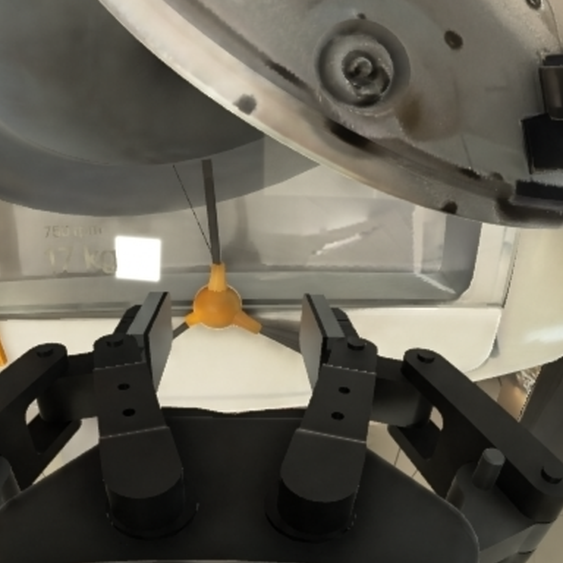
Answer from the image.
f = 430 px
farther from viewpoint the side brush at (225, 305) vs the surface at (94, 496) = side brush at (225, 305)
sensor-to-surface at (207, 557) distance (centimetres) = 5.1
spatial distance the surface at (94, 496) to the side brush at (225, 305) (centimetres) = 17.0
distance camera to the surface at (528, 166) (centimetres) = 13.1
